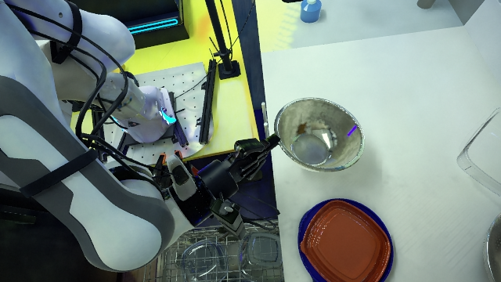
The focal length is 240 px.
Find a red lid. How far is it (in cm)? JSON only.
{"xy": [348, 236], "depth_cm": 51.1}
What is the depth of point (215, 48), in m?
1.03
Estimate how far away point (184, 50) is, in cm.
104.1
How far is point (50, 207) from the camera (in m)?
0.24
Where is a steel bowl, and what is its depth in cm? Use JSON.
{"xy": [325, 134], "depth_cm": 59.6}
